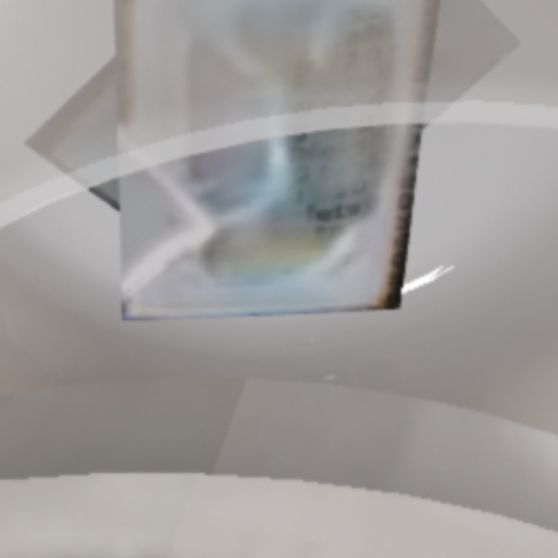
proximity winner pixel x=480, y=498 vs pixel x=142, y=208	pixel x=480, y=498
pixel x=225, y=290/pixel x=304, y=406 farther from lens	pixel x=225, y=290
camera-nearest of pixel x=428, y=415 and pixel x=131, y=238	pixel x=428, y=415
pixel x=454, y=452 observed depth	7.0 centimetres
